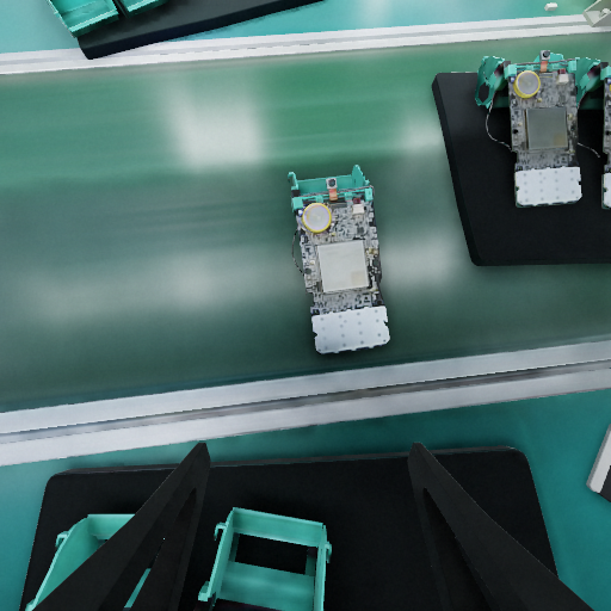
distance from camera to the point at (341, 446) in mm?
212 mm

If I drew a straight line from the point at (209, 332) to the point at (597, 355), how long would it be in mm?
340 mm

Tell me the distance from the camera to the point at (220, 380). In mm, please.
227 mm

